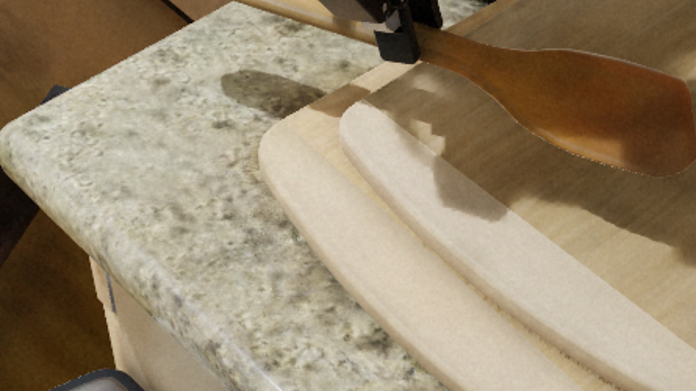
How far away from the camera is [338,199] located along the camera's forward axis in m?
0.917

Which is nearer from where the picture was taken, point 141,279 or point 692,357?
point 692,357

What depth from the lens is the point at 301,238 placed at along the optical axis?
0.920 meters

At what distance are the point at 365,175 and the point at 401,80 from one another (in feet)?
0.221

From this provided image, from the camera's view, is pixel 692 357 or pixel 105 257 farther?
pixel 105 257

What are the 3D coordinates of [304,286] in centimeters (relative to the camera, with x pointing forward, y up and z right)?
(89.7, -4.8, -2.3)

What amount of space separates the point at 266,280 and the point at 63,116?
0.175 m

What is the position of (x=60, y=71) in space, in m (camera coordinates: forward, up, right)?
(2.268, 0.164, -0.378)

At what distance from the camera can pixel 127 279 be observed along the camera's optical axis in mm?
920

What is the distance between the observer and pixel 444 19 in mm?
1039

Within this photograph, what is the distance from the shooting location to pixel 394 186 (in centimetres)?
89.7

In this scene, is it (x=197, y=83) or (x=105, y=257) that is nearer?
(x=105, y=257)

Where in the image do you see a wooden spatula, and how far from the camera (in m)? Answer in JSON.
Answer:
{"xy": [632, 119], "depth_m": 0.858}

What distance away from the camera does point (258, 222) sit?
0.929 meters

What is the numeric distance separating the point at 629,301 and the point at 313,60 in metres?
0.274

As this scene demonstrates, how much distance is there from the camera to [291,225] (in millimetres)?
927

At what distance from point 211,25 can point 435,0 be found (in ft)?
0.639

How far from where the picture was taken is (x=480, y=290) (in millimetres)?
864
